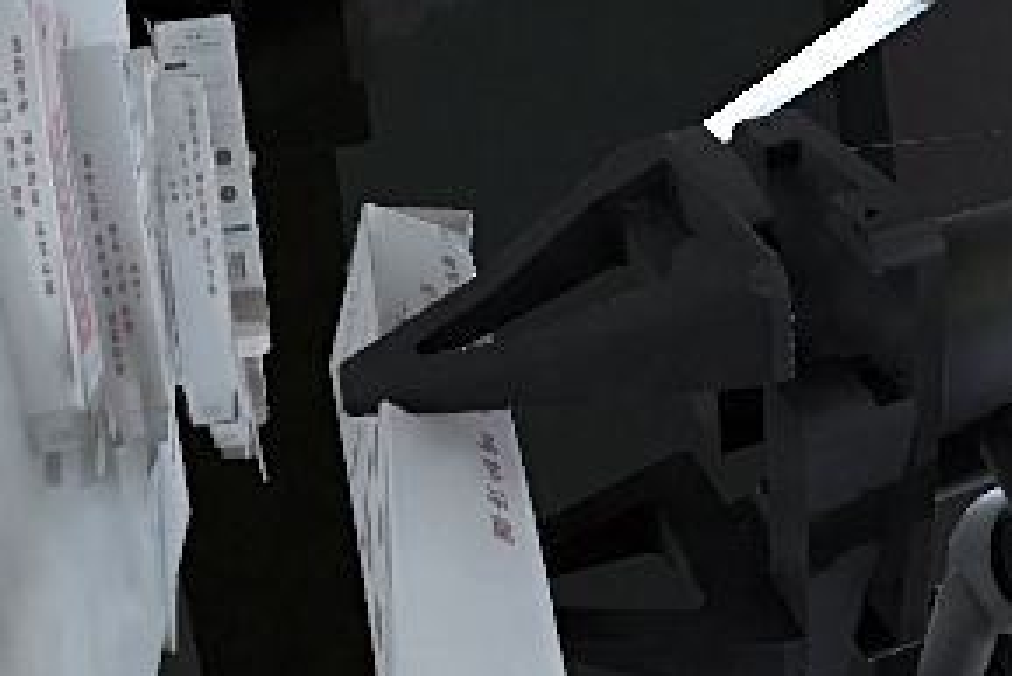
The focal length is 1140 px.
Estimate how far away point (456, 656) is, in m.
0.143
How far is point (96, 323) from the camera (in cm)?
50.3
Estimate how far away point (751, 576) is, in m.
0.223
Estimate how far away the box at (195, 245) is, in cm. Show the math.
Actual span ≈ 18.9 cm
Opposite edges: (176, 77), (216, 423)
Span in pixels = √((216 - 176)² + (423 - 77)²) = 348 px
Depth = focal length · actual span / span in pixels = 1140 · 18.9 / 348 = 61.9 cm
